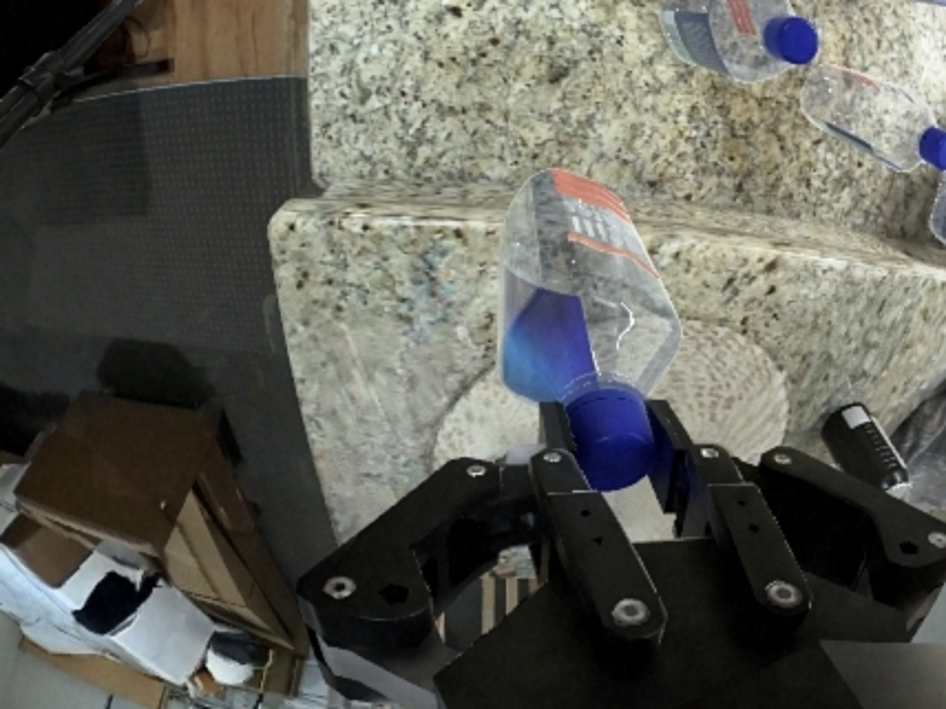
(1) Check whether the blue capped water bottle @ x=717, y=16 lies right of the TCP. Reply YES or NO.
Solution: YES.
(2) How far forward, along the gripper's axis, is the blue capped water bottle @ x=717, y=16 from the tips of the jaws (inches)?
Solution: 5.6 inches forward.
